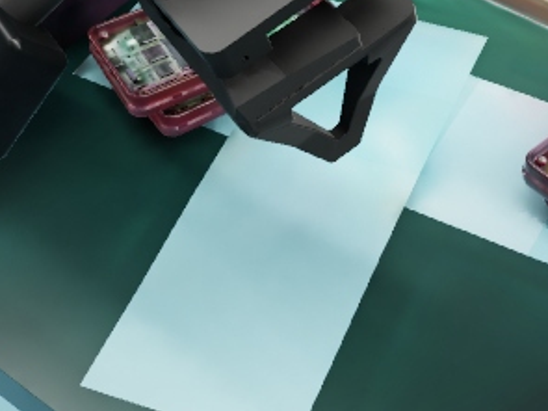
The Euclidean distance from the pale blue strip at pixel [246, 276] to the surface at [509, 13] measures 0.208 meters.
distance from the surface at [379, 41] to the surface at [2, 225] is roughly 0.218 meters
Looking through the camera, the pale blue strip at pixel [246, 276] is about 0.468 meters away.
